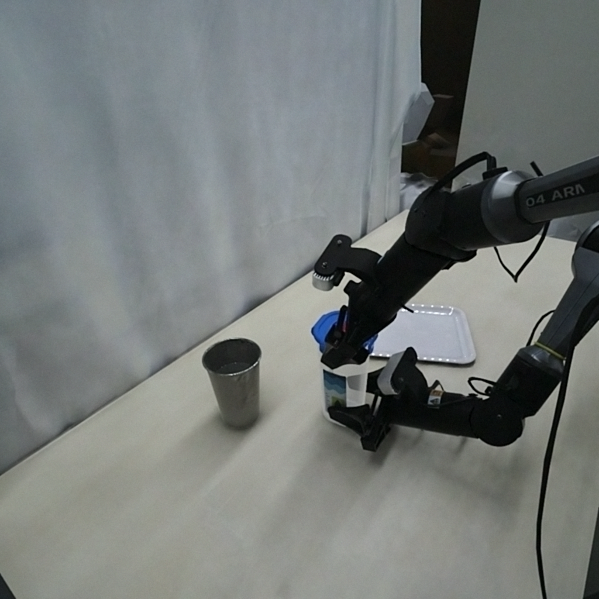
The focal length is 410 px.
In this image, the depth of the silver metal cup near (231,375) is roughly 22.7 inches.
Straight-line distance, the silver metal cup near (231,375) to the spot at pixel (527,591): 16.6 inches.
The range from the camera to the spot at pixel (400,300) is 18.4 inches.
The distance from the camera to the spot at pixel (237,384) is 23.4 inches.
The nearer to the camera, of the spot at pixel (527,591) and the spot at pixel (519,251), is the spot at pixel (527,591).
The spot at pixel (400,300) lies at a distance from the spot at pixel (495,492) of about 11.9 inches.
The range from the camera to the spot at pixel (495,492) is 21.5 inches.
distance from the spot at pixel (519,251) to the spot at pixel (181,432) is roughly 39.8 inches
